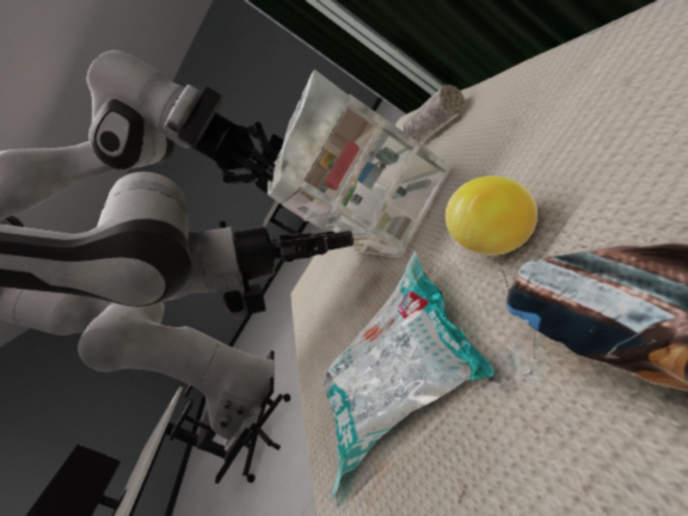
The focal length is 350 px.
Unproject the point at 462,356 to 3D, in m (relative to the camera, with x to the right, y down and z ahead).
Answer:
(0.094, 0.081, 0.297)

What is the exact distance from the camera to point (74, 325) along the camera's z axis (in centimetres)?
66.5

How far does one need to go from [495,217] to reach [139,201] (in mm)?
349

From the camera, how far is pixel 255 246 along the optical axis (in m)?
0.465

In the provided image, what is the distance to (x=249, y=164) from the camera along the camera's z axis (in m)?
0.594

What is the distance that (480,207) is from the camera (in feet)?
1.041

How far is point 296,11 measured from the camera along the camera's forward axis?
98.5 centimetres

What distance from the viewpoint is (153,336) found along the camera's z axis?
0.665m

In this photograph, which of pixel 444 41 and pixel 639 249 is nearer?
pixel 639 249

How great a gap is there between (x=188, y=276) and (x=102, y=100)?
381 mm

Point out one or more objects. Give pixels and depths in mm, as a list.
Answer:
- brown snack bag (659, 336): 171 mm
- clear drawer box (409, 176): 536 mm
- teal snack bag (398, 349): 355 mm
- yellow pear (471, 209): 319 mm

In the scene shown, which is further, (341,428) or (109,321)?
(109,321)

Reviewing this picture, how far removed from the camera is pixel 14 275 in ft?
0.952

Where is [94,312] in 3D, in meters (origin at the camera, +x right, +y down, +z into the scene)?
(-0.543, 0.119, 0.694)

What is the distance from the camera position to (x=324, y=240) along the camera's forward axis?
45.6cm

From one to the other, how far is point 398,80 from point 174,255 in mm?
917

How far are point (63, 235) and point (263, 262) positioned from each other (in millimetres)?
230

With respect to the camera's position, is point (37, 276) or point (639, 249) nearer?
point (639, 249)
